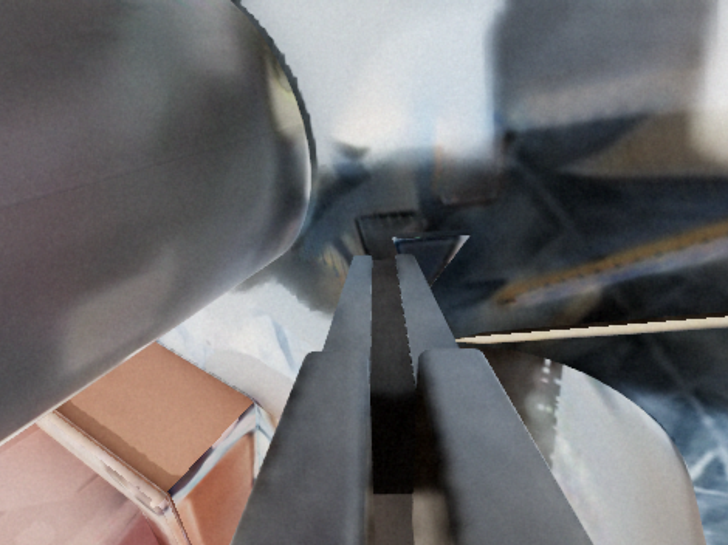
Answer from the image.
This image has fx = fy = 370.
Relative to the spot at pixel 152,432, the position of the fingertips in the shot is higher.
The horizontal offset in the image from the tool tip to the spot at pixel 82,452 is 12.0 centimetres left.
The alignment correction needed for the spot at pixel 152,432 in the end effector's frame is 9.8 centimetres left and 8.5 centimetres down.
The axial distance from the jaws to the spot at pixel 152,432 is 3.6 centimetres.
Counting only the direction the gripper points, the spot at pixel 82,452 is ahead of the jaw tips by 2.4 centimetres.
